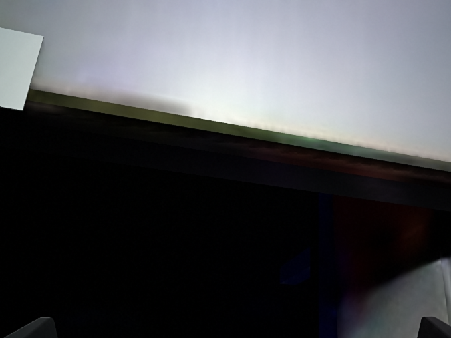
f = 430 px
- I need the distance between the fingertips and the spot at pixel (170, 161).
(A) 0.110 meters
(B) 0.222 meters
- B
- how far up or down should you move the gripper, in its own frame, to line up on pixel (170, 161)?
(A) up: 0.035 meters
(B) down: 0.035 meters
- B
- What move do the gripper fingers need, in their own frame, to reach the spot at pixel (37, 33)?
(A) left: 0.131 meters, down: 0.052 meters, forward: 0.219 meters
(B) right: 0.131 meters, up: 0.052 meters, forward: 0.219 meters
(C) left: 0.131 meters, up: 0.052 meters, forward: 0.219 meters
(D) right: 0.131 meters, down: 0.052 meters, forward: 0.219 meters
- C
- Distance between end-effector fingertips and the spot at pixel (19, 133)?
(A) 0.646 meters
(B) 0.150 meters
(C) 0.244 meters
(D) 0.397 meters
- C
